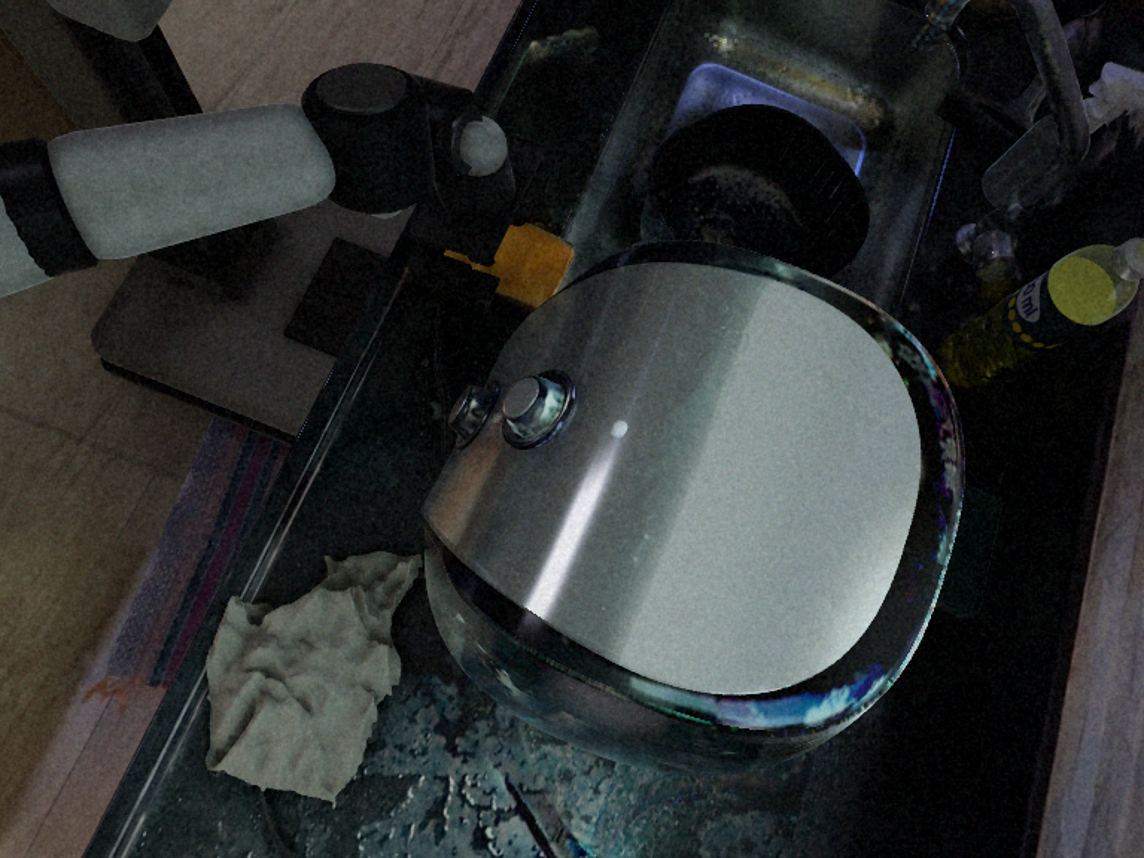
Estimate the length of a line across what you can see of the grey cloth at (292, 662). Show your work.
Actual size ≈ 13.3 cm
Edge pixels: (210, 646), (398, 684)
Size in pixels = √((398 - 210)² + (684 - 646)²) = 192 px
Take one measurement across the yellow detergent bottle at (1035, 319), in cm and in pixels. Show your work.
Actual size ≈ 5.3 cm
Edge pixels: (1016, 290), (1054, 348)
Size in pixels = √((1054 - 1016)² + (348 - 290)²) = 69 px
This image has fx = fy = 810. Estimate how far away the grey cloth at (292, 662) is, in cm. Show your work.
Depth = focal length · actual size / size in pixels = 810 · 13.3 / 192 = 56.1 cm
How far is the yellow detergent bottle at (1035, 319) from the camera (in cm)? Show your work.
Depth = focal length · actual size / size in pixels = 810 · 5.3 / 69 = 62.2 cm
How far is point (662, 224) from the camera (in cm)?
79.9
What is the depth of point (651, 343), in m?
0.383
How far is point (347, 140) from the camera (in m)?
0.414
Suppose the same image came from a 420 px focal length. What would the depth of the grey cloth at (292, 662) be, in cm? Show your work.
Depth = focal length · actual size / size in pixels = 420 · 13.3 / 192 = 29.1 cm
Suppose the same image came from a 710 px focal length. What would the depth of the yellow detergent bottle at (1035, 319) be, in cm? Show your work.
Depth = focal length · actual size / size in pixels = 710 · 5.3 / 69 = 54.5 cm
